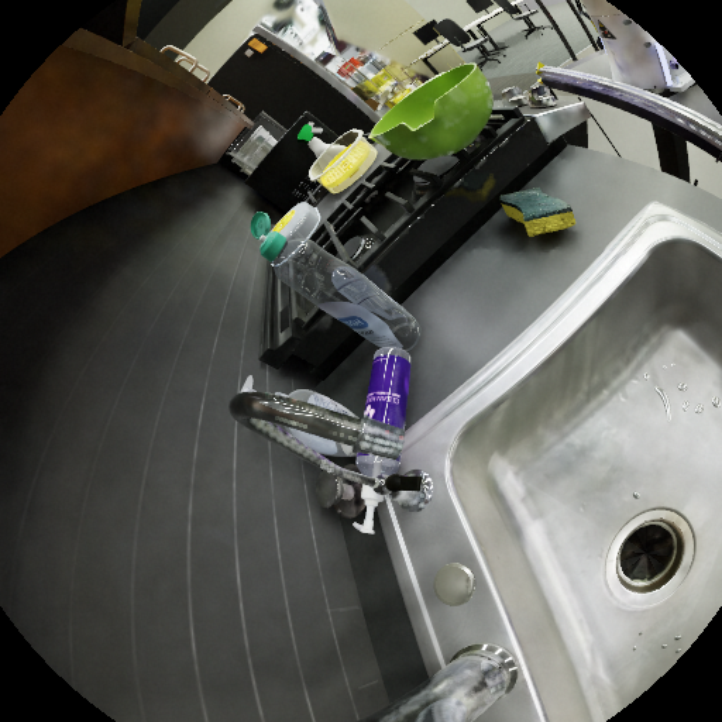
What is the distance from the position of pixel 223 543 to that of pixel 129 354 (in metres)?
0.230

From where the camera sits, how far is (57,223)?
258 mm

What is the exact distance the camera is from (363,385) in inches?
17.02

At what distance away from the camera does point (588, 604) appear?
185 mm

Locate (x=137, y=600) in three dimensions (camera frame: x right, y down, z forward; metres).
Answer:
(-0.165, 0.177, 0.127)

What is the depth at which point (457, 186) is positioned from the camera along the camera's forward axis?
1.126 ft

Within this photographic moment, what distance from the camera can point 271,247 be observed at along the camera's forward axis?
0.907 ft

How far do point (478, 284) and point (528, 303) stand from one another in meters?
0.080

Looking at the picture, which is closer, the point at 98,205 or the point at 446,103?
the point at 446,103

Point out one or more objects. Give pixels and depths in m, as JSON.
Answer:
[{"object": "sponge", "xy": [539, 203], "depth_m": 0.276}, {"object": "clear box", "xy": [253, 145], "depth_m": 0.894}, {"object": "purple bottle", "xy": [382, 399], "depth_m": 0.321}, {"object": "green colander bowl", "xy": [411, 121], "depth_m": 0.378}, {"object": "faucet", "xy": [286, 413], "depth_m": 0.077}, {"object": "clear bottle", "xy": [378, 322], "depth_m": 0.344}]

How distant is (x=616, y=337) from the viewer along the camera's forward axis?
254mm

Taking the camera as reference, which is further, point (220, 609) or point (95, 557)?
point (220, 609)

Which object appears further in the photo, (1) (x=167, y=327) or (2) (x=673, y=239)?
(1) (x=167, y=327)

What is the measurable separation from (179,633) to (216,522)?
0.116 m

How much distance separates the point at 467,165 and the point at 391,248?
16.3 cm

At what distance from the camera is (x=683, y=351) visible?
21.6cm

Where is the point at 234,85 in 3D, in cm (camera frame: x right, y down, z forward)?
(-66.3, -144.8, 100.3)

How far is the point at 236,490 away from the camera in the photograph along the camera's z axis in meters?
0.275
